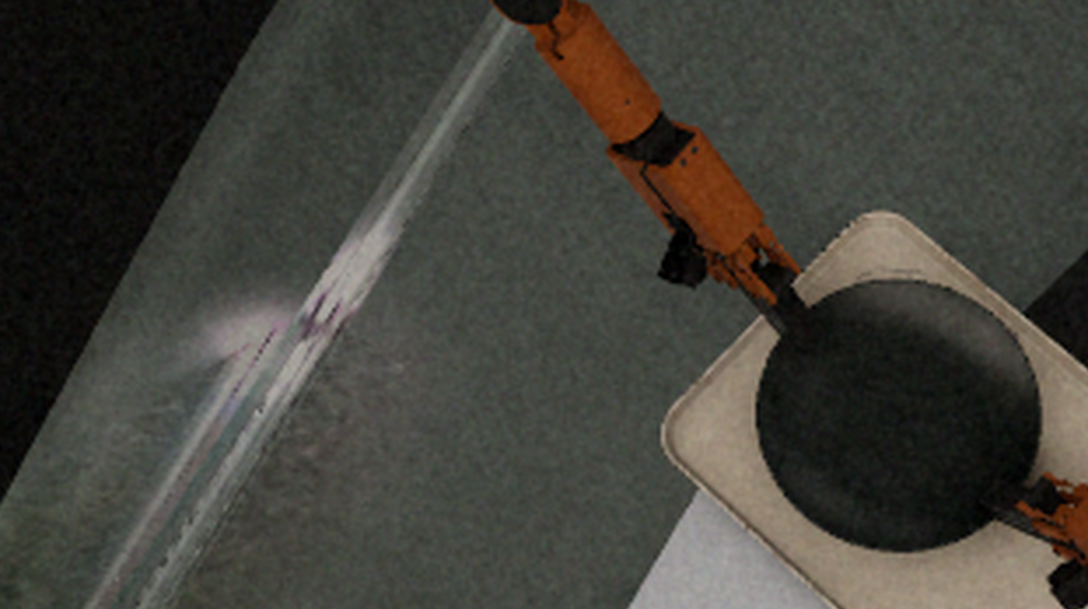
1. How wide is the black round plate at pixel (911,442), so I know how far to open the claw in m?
Approximately 0.208m.
